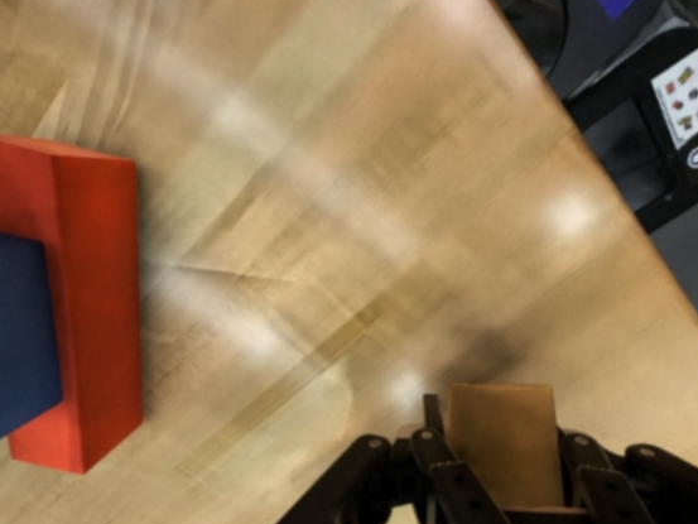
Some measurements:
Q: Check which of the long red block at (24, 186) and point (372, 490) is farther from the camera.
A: the long red block at (24, 186)
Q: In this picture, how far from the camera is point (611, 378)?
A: ~5.6 inches
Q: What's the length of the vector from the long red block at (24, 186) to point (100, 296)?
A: ~1.9 inches
